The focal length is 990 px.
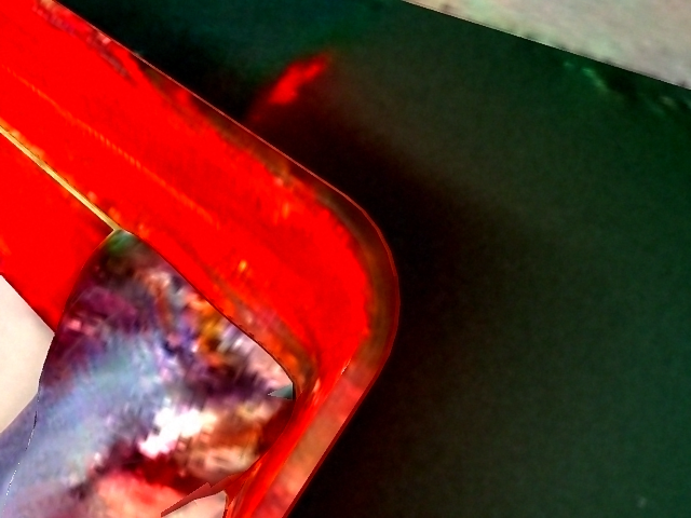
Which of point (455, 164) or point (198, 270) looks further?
point (455, 164)

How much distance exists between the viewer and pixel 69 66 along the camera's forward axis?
30.9 cm

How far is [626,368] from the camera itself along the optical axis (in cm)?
32.1

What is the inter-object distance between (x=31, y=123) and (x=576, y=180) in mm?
184

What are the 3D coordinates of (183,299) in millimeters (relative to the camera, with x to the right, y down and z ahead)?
(-49, 12, 299)

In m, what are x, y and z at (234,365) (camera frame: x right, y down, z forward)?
(-0.032, 0.031, 0.288)

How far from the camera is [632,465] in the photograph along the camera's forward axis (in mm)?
318

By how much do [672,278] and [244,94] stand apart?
0.565ft

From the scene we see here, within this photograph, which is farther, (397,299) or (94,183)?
(94,183)

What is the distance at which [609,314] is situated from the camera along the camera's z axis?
325 millimetres

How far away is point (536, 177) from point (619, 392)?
7.7 centimetres

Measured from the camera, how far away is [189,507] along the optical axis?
0.289 meters

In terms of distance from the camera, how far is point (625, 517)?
31.7cm

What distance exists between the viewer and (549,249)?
13.16 inches

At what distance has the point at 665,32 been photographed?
32.6cm

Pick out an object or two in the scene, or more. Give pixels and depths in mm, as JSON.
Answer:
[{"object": "crumpled plastic packaging", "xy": [123, 362], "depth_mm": 298}, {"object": "red plastic tray", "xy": [285, 216], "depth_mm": 277}]

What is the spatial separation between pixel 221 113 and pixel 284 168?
1.06 inches

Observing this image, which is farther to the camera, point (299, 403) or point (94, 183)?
point (94, 183)
